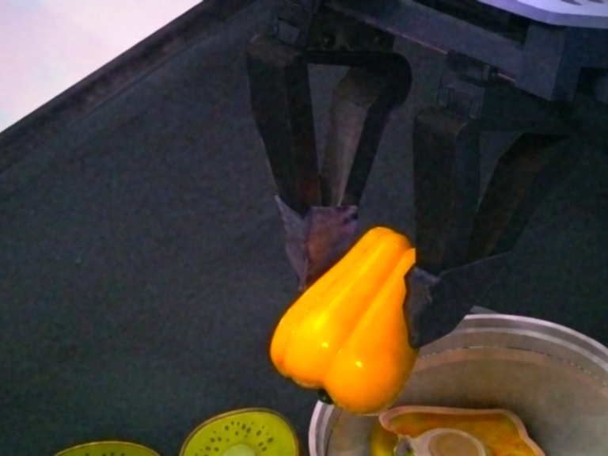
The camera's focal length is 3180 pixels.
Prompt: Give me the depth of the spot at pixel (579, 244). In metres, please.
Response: 1.22

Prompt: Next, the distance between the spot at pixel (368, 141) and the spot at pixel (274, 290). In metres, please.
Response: 0.20

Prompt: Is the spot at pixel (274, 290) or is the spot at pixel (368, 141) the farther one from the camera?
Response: spot at pixel (274, 290)

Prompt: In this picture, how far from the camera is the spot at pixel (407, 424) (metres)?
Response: 1.11

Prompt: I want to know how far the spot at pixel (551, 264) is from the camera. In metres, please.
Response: 1.21

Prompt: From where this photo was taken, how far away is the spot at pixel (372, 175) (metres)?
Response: 1.26

